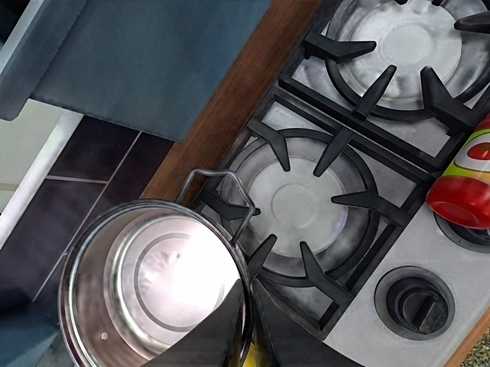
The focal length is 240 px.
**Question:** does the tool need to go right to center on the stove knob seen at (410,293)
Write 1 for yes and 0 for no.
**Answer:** 1

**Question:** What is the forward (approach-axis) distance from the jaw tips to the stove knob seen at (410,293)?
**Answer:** Roughly 17 mm ahead of the tips.

